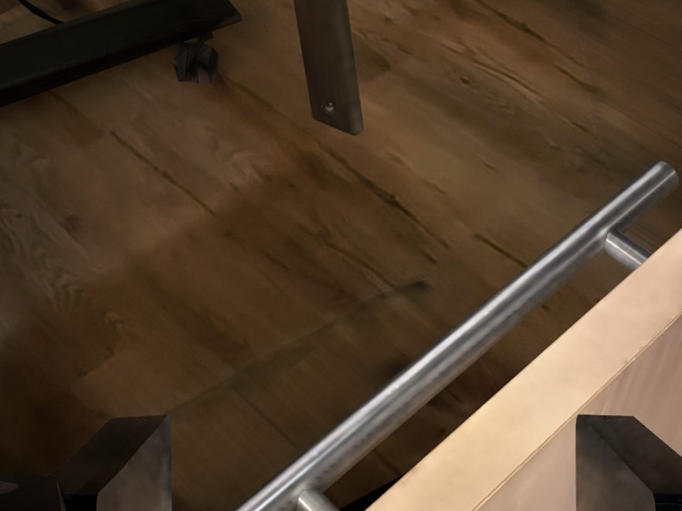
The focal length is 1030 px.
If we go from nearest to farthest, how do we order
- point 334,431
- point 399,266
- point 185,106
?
1. point 334,431
2. point 399,266
3. point 185,106

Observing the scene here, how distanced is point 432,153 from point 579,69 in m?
0.250

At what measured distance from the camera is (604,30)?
4.573 feet

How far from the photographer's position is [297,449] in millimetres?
1001

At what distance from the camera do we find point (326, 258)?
115.4 cm

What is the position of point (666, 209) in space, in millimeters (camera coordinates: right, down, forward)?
(376, -53, 1181)

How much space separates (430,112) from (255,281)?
0.339 m

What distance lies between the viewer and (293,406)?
3.389 feet

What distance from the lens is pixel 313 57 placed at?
28.2 cm

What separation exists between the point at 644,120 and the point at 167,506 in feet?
4.056

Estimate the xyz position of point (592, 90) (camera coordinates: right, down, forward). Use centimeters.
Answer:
(32.3, -21.2, 131.7)

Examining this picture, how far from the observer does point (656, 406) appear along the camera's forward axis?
31.5 centimetres

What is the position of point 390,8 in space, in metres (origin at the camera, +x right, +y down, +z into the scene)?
(0.069, -0.346, 1.442)

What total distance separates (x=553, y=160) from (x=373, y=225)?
0.240 meters

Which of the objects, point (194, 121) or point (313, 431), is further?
point (194, 121)

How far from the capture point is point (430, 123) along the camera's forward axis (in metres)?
1.289

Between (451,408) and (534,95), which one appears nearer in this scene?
(451,408)

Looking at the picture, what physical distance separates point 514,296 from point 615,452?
20.3 centimetres

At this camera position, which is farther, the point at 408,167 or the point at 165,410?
the point at 408,167

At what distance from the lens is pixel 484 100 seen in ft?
4.306

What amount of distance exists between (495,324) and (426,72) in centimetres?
108.1

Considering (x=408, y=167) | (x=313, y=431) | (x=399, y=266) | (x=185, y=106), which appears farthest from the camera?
(x=185, y=106)

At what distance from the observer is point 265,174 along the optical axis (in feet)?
4.079
